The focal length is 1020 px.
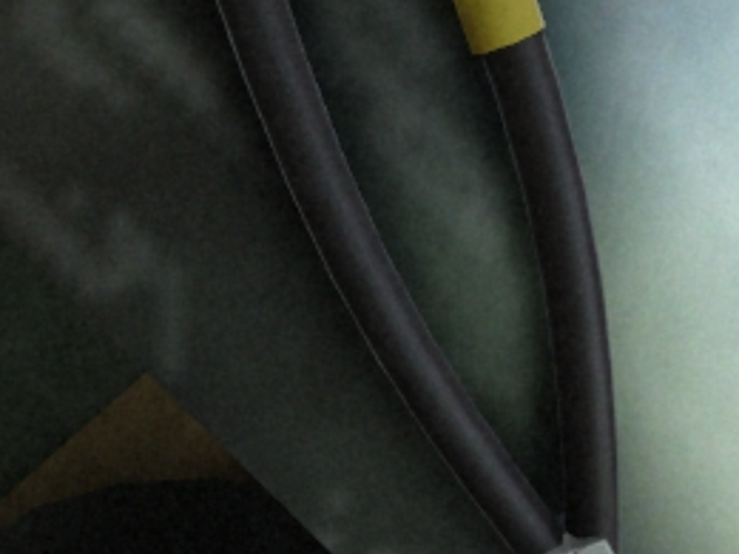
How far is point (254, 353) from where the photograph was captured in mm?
178

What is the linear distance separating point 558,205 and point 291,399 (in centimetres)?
5.9

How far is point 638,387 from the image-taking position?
0.585ft

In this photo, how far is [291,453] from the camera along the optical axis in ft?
0.603

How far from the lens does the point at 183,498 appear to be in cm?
72.8

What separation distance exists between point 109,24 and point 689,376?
113 mm

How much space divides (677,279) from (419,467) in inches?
2.23

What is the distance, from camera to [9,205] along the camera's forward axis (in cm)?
17.1

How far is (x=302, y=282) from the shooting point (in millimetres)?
174

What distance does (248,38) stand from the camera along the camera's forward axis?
0.151 metres

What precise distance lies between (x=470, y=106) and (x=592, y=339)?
1.67 inches

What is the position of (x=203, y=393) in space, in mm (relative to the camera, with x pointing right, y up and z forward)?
(-29, -21, 181)

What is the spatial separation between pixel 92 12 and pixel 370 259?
0.057 meters

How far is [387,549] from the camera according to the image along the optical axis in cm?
18.9

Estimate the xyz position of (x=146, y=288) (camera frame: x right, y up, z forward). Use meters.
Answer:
(-0.038, -0.002, 0.175)

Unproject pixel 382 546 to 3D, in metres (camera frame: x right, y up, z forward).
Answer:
(0.002, -0.051, 0.189)

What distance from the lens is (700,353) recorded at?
0.176 m

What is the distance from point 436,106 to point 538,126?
0.73 inches
